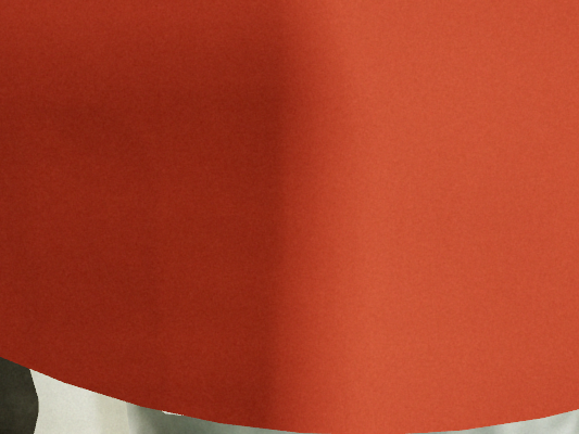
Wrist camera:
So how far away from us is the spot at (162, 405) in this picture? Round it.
2 in.
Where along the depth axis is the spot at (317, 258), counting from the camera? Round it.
2 in.
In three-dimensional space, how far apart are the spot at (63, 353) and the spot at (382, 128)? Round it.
1 in.
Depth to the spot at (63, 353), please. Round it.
2 in.
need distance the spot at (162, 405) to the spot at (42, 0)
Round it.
1 in.
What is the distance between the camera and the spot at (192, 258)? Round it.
2 in.
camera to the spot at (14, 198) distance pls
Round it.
2 in.
